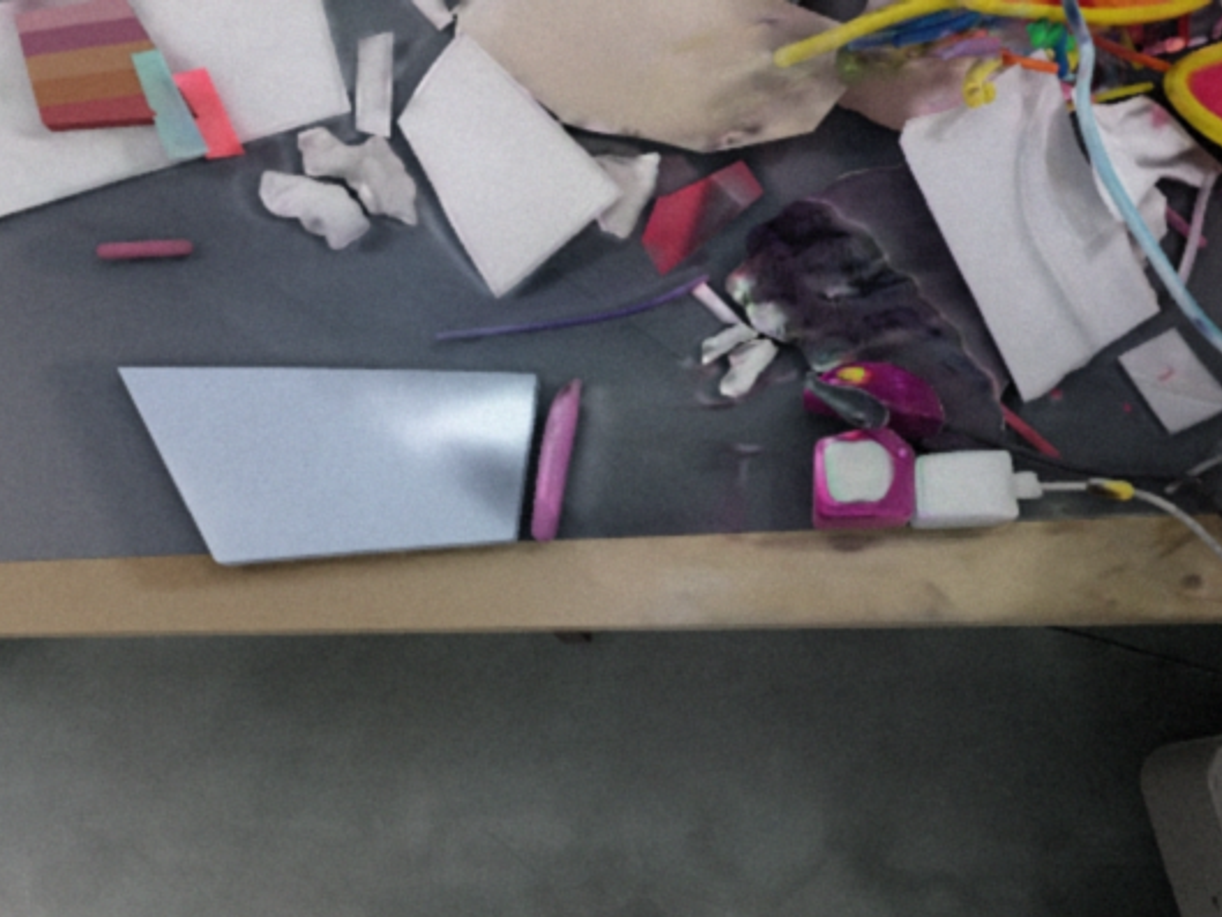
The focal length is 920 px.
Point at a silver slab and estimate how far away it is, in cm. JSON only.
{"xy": [222, 456], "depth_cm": 57.9}
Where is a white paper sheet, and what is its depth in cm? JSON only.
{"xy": [1017, 188], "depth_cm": 55.3}
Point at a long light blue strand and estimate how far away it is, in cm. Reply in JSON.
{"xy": [1153, 257], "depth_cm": 52.5}
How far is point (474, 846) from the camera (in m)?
1.20
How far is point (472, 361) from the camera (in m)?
0.61
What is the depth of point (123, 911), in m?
1.20
